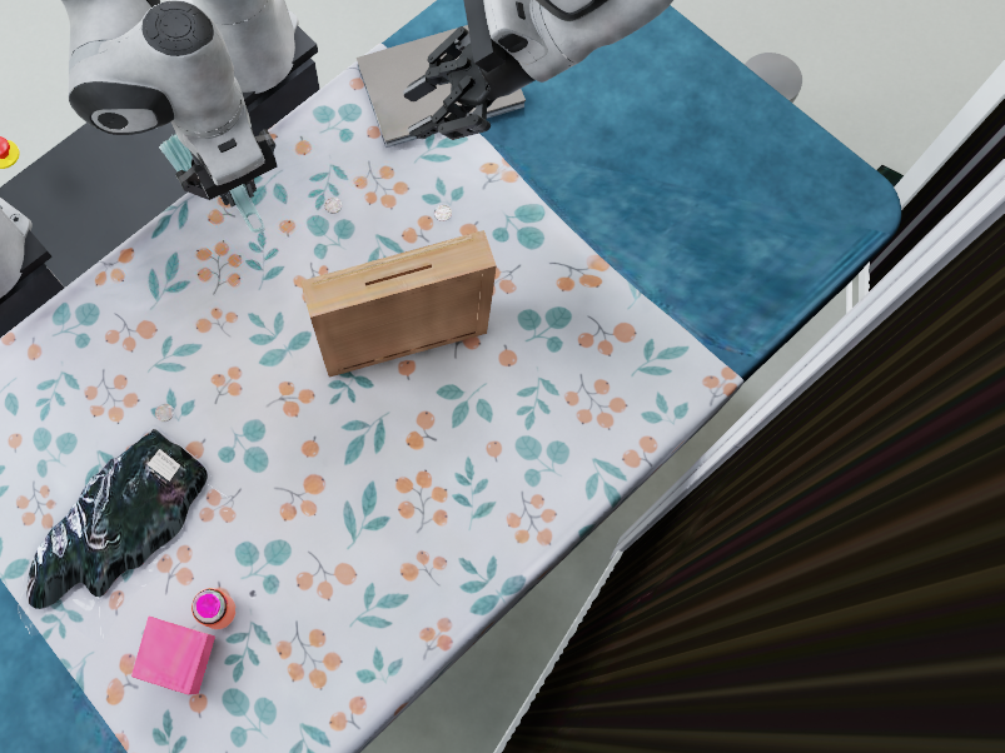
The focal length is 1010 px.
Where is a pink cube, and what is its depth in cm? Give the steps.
Pixel: (168, 651)
Edges: (140, 646), (206, 666)
Size in pixels = sqrt((206 - 140)**2 + (666 - 646)**2) = 69 px
Physical size ~ 8.4 cm
Depth = focal length * physical size / size in pixels = 1010 * 8.4 / 69 = 123.0 cm
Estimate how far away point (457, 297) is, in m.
1.22
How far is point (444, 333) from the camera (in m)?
1.33
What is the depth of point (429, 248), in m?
1.17
